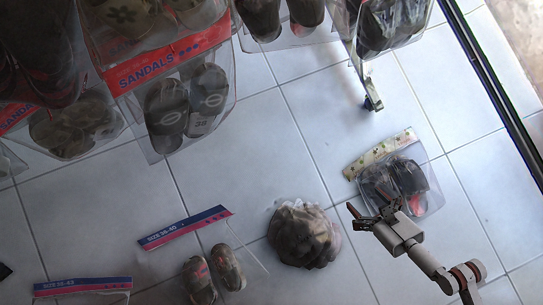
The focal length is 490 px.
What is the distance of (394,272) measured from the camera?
1.430 m

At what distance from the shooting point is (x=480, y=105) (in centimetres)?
159.1

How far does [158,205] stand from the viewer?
4.524 feet

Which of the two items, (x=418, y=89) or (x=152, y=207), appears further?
(x=418, y=89)

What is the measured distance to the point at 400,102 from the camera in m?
1.554

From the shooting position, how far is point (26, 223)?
1320 mm

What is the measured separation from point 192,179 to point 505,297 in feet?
3.280

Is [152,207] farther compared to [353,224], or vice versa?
[152,207]

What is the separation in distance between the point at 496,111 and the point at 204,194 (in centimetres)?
98.7

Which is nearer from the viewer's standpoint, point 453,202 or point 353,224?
point 353,224

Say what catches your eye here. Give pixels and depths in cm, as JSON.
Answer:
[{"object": "brown cloth", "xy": [307, 231], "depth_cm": 130.9}]

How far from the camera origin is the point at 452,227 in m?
1.485

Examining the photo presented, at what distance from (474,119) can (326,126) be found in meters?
0.494

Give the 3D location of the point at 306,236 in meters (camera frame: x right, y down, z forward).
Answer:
(0.094, 0.228, 1.315)

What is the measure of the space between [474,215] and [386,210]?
1.730 feet

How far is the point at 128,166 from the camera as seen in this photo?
139.1 centimetres

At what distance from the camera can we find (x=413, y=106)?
155.8cm

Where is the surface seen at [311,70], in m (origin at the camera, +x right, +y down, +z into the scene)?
(0.127, -0.259, 1.536)
